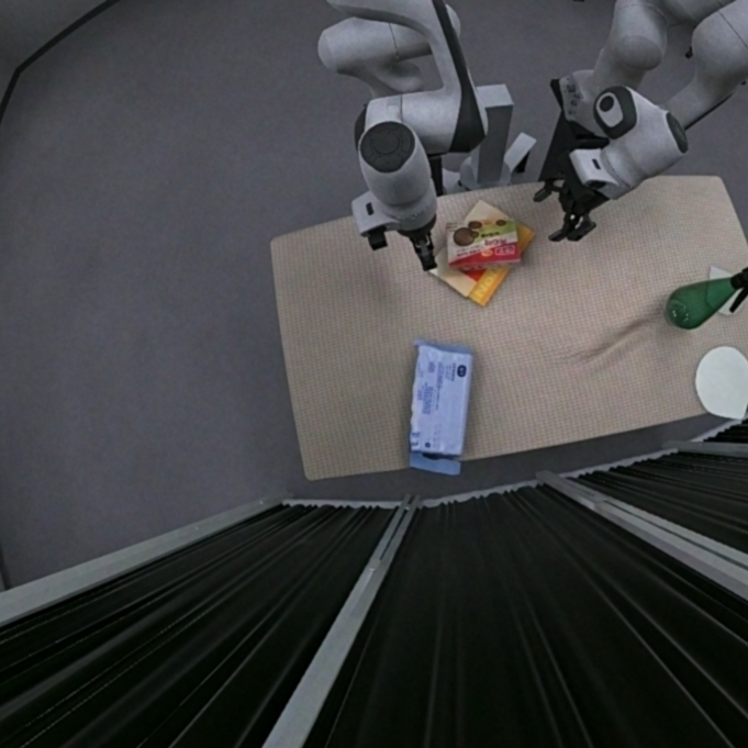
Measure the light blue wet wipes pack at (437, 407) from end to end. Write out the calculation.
Physical span ~ 25.3 cm
Endpoints: (431, 471), (443, 345)
Span in the image = sqrt((443 - 431)**2 + (471 - 345)**2) = 127 px
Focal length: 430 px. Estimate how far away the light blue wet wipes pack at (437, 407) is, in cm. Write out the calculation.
Distance from the camera = focal length * physical span / span in the image = 430 * 25.3 / 127 = 85.7 cm
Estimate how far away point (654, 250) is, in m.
0.865
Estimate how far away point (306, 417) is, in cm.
91.1
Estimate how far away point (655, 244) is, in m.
0.865
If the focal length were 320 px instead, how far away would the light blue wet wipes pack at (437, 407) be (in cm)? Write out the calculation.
Distance from the camera = focal length * physical span / span in the image = 320 * 25.3 / 127 = 63.7 cm
